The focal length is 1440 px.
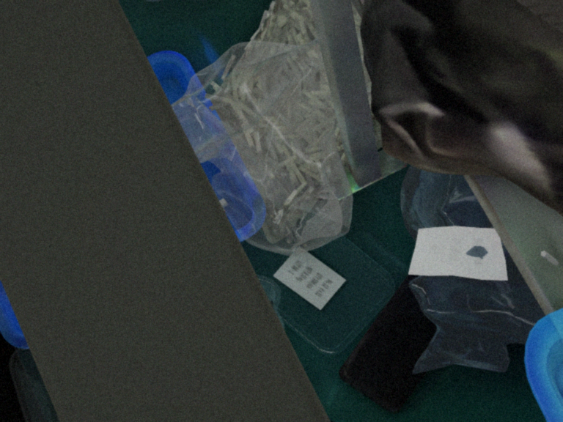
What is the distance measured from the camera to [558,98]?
103.9 centimetres

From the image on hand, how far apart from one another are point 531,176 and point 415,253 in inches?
14.82

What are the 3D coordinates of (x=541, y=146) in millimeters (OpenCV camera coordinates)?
(190, -47, 1057)

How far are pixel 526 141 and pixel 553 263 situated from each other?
3.86 inches

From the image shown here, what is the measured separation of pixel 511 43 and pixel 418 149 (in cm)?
13.2

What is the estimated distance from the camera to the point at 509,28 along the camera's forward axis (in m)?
1.05

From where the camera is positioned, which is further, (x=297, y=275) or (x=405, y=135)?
(x=297, y=275)

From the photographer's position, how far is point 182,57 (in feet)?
5.52

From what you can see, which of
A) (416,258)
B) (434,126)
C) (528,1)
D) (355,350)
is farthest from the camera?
(355,350)

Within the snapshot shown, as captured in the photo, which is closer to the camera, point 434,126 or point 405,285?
point 434,126

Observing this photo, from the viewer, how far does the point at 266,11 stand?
1.68 m

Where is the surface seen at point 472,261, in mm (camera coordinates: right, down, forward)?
(190, 51, 1433)

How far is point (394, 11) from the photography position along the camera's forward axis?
1127 millimetres

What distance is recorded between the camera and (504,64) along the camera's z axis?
1.06 m

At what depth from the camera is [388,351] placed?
154.9cm

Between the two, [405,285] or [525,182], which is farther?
[405,285]

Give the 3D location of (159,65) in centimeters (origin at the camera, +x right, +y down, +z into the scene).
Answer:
(-14.3, -17.1, 169.1)

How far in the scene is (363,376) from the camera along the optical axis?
1543 mm

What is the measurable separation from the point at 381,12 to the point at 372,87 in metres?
0.06

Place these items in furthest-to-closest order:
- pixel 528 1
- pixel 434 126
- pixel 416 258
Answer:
pixel 416 258 → pixel 434 126 → pixel 528 1

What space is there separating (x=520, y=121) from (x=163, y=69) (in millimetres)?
719

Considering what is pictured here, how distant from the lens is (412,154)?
1169mm

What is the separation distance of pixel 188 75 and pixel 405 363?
42.3 centimetres
